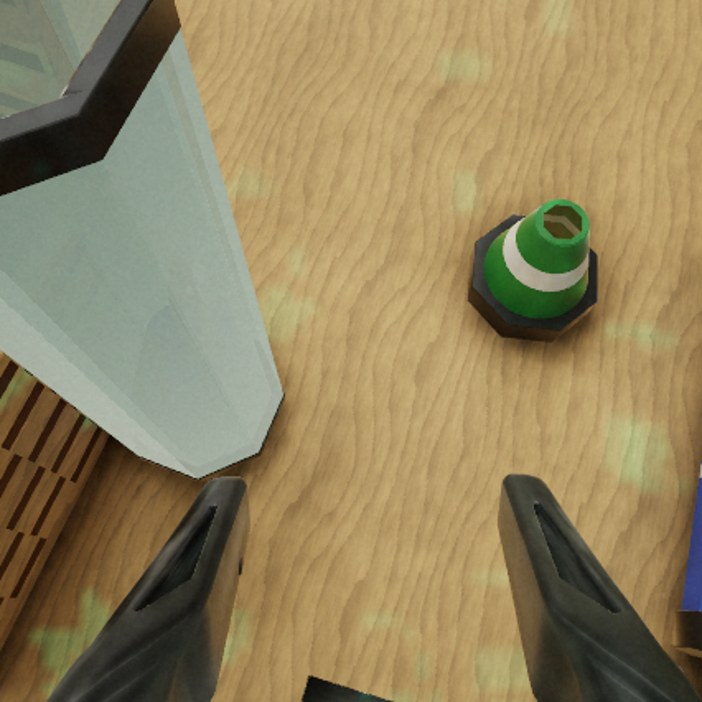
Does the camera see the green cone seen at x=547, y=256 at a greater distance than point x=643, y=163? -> Nope.
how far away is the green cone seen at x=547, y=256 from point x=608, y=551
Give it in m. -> 0.073
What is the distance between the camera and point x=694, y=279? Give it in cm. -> 20.0
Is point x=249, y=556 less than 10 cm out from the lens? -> Nope.
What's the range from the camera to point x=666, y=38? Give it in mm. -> 230
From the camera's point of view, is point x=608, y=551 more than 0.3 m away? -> Nope.
